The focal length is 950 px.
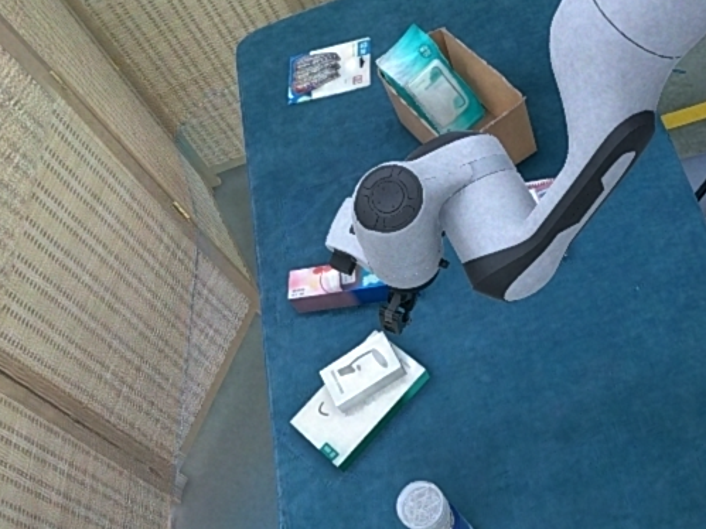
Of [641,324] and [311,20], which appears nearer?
[641,324]

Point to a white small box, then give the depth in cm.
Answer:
(348, 376), 138.0 cm

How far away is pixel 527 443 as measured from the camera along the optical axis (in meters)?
1.295

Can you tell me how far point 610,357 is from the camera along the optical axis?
1.317 metres

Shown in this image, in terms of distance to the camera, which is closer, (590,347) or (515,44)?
(590,347)

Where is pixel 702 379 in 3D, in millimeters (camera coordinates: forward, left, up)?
(1257, -463, -153)

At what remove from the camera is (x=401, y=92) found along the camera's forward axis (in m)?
1.547

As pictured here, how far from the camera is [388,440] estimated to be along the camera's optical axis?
136.8 cm

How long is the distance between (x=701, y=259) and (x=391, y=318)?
504mm

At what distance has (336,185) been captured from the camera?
1.650 m

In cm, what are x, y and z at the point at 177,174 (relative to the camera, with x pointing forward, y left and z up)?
(233.6, 43.2, 22.1)

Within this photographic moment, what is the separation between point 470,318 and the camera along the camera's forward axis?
1.424 m

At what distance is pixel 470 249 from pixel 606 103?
20.8 centimetres

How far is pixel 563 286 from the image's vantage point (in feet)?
4.586

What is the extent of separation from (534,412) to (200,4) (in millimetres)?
1408

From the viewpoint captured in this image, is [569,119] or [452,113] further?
[452,113]

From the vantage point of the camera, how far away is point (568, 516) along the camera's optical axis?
1.226 m

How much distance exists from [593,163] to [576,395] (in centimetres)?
55.6
